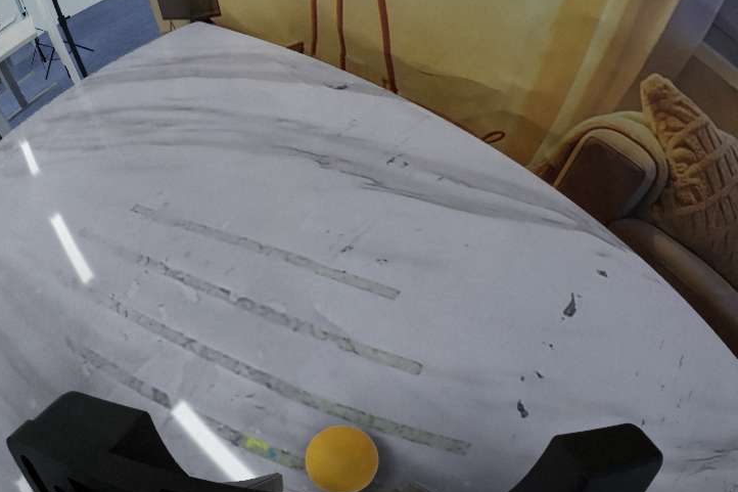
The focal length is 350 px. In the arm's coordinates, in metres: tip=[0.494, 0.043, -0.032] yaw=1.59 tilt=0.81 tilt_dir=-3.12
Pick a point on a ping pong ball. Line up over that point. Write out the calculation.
Ping pong ball: at (342, 447)
Spot straight below the gripper: (345, 483)
Gap right in the picture ≈ -0.002 m
Gap up in the picture ≈ 0.019 m
Picture right, in the arm's axes = (cos(yaw), sin(yaw)) = (cos(1.59), sin(1.59)) = (-0.019, 1.000)
Picture up, in the arm's axes = (-sin(yaw), cos(yaw)) = (-1.000, -0.019)
Move = gap right × picture right + gap up × picture up = -0.002 × (-0.019, 1.000) + 0.019 × (-1.000, -0.019) = (-0.019, -0.002) m
Goal = tip + move = (0.494, 0.043) + (-0.019, -0.002) = (0.475, 0.041) m
Distance to move = √((-0.019)² + (-0.002)²) = 0.019 m
Lined up already (within 0.02 m)? 0.019 < 0.02, so yes
